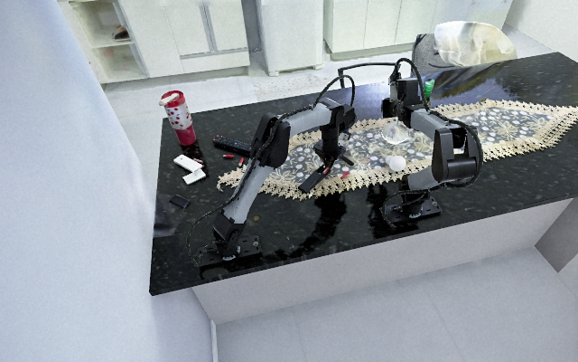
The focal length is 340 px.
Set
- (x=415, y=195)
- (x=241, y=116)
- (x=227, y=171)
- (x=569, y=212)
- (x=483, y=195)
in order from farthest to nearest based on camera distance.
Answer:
(x=569, y=212)
(x=241, y=116)
(x=227, y=171)
(x=483, y=195)
(x=415, y=195)

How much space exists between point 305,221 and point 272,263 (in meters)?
0.192

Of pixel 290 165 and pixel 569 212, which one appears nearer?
pixel 290 165

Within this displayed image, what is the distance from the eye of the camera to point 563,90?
1.585 metres

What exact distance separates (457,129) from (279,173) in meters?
0.677

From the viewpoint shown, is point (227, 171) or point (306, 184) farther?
point (227, 171)

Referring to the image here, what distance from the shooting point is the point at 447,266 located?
2012 mm

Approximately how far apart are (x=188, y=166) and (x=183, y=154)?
0.113 metres

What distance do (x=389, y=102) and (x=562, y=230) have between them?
4.816 feet

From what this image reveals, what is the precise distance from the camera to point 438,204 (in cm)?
115.5

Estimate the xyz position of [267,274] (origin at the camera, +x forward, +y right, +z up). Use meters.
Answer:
(1.616, -0.101, -0.446)

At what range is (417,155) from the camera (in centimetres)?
134.2

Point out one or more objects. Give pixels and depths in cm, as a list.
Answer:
- black remote (246, 147): 141.2 cm
- floral table runner (520, 122): 144.1 cm
- white light bulb (396, 160): 124.9 cm
- cherry print tumbler (181, 119): 137.4 cm

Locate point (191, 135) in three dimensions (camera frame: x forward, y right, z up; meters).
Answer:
(1.453, -0.421, 0.196)

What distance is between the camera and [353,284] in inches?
74.84

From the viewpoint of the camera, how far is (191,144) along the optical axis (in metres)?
1.483

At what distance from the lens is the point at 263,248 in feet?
3.581

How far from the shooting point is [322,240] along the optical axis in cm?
109.9
